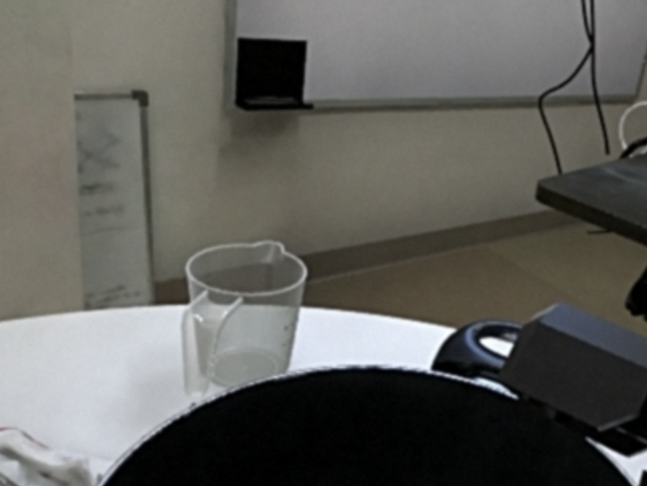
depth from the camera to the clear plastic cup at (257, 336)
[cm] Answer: 56.1
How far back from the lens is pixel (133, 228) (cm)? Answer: 196.2
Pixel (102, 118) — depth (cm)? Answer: 184.5
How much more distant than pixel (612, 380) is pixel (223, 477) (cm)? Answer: 24.8
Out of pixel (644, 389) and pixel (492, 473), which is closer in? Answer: pixel (644, 389)
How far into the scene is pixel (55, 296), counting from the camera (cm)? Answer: 182.0
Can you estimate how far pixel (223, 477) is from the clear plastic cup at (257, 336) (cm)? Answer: 15.2
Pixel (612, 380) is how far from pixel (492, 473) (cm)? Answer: 27.8
